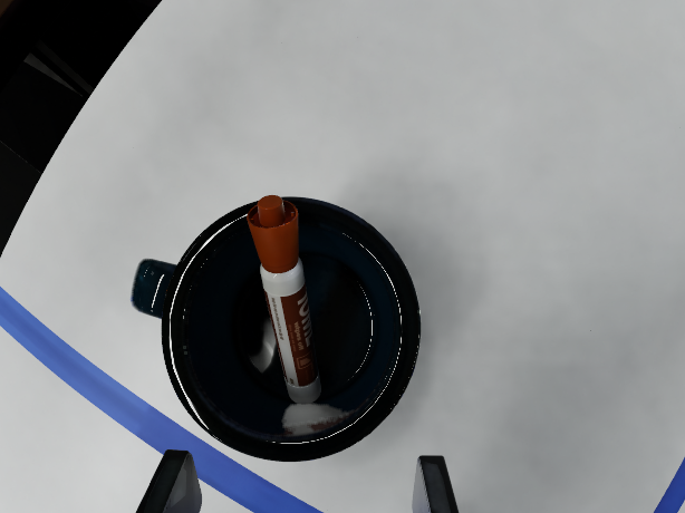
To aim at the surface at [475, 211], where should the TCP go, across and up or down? 3.5 inches right, 1.6 inches up
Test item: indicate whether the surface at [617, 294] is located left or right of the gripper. Right
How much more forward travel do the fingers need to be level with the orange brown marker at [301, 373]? 3.5 inches
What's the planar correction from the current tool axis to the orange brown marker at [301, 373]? 0.4 inches left, 0.9 inches down
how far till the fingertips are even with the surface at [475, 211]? 6.7 inches
